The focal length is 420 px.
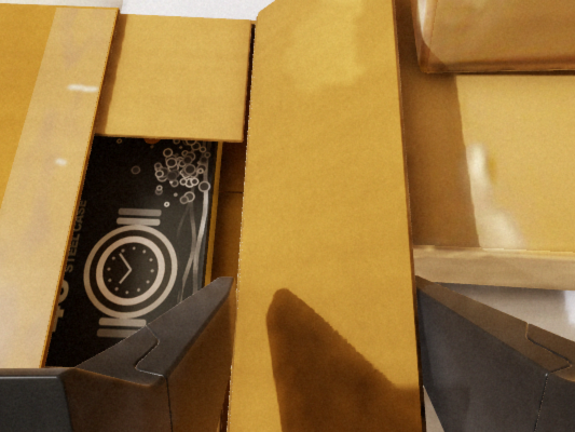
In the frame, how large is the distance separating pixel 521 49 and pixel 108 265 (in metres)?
0.163

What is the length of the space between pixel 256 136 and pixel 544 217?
92 mm

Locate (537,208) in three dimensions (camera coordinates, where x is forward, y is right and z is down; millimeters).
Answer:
(124, 72, -2)

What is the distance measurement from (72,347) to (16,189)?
62 mm

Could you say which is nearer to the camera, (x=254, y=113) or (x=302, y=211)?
(x=302, y=211)

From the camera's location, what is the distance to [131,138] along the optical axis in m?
0.187

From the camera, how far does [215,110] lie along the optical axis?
0.156 meters

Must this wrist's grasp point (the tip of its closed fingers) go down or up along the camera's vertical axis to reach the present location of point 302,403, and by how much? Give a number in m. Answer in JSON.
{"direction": "down", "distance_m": 0.025}

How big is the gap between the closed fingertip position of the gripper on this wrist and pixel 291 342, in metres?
0.014

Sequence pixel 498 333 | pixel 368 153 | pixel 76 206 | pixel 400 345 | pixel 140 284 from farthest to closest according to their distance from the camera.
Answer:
1. pixel 140 284
2. pixel 76 206
3. pixel 368 153
4. pixel 400 345
5. pixel 498 333

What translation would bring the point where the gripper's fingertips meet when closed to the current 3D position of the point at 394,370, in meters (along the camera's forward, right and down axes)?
(-0.019, 0.015, 0.012)

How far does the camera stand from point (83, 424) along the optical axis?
0.037 metres

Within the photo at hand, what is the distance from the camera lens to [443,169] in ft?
0.435

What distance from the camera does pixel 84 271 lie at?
16.6 centimetres

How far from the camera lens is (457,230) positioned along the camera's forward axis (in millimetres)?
126

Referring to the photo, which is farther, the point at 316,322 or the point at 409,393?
the point at 316,322

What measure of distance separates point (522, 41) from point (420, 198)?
5.3 centimetres

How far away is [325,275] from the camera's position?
0.361 ft

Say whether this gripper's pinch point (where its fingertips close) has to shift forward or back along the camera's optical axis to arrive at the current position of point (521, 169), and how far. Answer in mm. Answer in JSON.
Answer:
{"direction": "forward", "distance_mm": 18}

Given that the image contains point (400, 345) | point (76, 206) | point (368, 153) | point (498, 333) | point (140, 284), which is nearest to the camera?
point (498, 333)

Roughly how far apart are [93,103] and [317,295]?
10.8 centimetres

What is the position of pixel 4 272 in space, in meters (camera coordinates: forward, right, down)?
(0.129, -0.089, 0.018)

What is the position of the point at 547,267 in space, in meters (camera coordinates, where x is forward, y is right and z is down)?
(0.135, 0.082, 0.016)

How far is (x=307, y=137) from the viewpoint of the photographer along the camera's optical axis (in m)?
0.129

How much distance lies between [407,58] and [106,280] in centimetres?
14.0

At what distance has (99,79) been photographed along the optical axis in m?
0.155

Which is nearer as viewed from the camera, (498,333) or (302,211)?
(498,333)
